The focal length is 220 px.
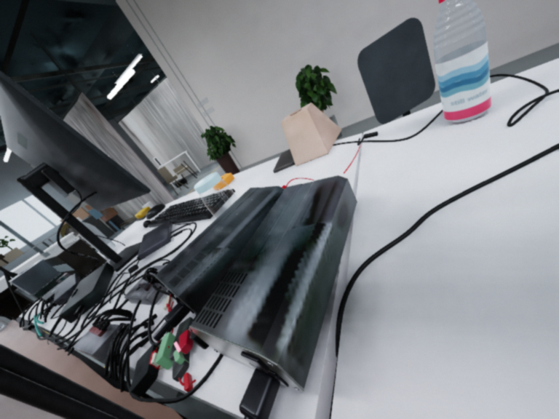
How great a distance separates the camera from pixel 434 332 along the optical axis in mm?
162

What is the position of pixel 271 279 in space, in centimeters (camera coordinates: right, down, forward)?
(-0.8, 6.6, 20.7)

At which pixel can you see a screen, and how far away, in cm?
(43,137), 49.1 cm

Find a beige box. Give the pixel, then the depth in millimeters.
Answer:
[319, 131], 575 millimeters

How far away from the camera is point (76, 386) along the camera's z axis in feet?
0.24

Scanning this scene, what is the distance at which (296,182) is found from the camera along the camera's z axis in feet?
1.70

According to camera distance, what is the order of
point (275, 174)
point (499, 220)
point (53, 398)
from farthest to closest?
point (275, 174) > point (499, 220) > point (53, 398)

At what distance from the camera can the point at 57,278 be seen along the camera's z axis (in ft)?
2.60

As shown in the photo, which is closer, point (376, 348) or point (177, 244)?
point (376, 348)

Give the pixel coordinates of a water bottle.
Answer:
[466, 37]

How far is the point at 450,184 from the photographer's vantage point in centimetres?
27.3

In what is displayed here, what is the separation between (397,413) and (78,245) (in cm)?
96.4

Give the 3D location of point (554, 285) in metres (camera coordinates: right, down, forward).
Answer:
(0.189, 0.052, 0.150)

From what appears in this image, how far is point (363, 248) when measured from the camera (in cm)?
25.9

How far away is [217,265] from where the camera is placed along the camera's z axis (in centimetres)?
31.0

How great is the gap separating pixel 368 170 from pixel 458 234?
0.679 feet

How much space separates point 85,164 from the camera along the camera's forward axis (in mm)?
526

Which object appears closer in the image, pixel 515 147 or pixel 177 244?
pixel 515 147

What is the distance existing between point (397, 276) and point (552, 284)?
97 mm

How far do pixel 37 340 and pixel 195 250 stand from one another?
53.0cm
